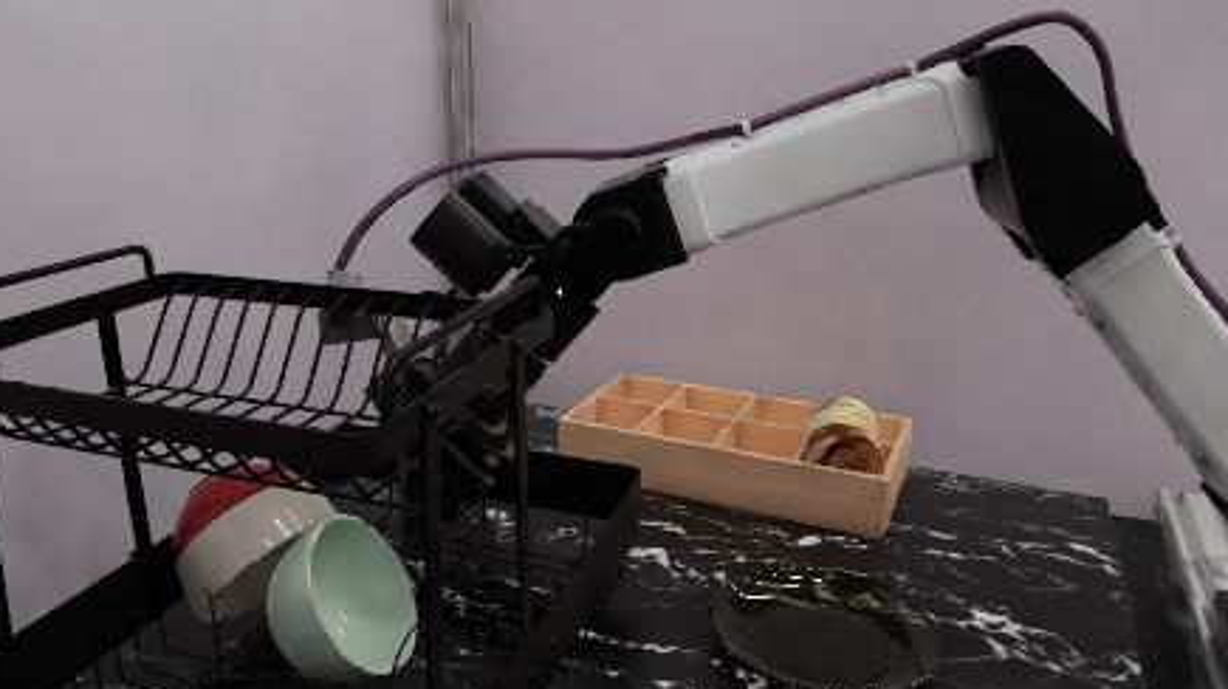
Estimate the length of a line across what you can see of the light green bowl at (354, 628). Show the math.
Real size: about 9.7 cm
Edges: (319, 522), (358, 680)
Size in pixels = sqrt((358 - 319)^2 + (680 - 522)^2) = 163 px
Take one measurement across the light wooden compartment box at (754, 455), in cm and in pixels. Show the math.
Real size: about 31.5 cm
Edges: (559, 422), (902, 480)
Size in pixels = sqrt((902 - 559)^2 + (480 - 422)^2) = 348 px
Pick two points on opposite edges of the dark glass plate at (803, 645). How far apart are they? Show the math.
Real size: about 15.7 cm
Edges: (709, 609), (945, 656)
Size in pixels = sqrt((945 - 709)^2 + (656 - 609)^2) = 241 px
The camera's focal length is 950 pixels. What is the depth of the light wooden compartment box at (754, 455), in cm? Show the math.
Depth = focal length * real size / size in pixels = 950 * 31.5 / 348 = 86.0 cm
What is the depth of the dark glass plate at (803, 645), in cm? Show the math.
Depth = focal length * real size / size in pixels = 950 * 15.7 / 241 = 61.9 cm
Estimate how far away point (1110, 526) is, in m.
0.830
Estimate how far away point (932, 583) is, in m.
0.743
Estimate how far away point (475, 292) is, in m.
0.611
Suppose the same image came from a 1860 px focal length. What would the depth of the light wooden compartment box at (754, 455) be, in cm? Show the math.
Depth = focal length * real size / size in pixels = 1860 * 31.5 / 348 = 168.4 cm
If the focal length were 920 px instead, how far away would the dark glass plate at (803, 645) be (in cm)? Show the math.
Depth = focal length * real size / size in pixels = 920 * 15.7 / 241 = 59.9 cm
